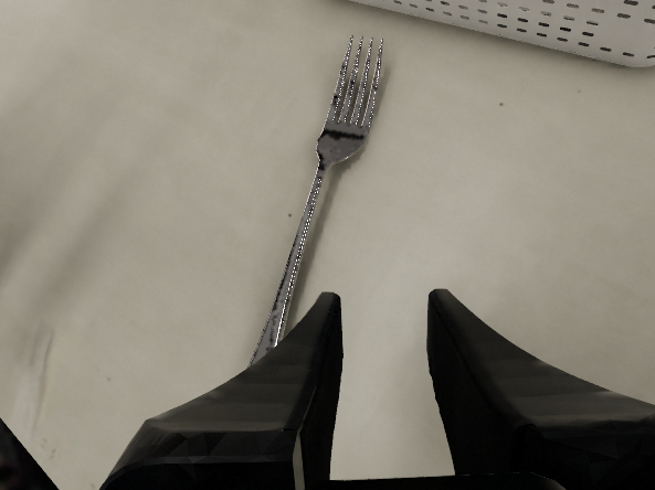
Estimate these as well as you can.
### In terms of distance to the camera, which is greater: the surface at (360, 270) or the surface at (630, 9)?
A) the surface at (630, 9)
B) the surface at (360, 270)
B) the surface at (360, 270)

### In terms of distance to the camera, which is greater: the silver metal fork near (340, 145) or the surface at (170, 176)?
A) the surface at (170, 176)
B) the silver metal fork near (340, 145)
A) the surface at (170, 176)

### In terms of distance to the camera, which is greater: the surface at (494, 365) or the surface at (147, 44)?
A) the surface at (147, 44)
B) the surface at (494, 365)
A) the surface at (147, 44)

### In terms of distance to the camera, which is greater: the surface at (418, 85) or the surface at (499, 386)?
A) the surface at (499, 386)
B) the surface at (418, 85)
B) the surface at (418, 85)

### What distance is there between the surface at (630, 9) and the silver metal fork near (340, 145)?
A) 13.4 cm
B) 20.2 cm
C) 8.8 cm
A) 13.4 cm

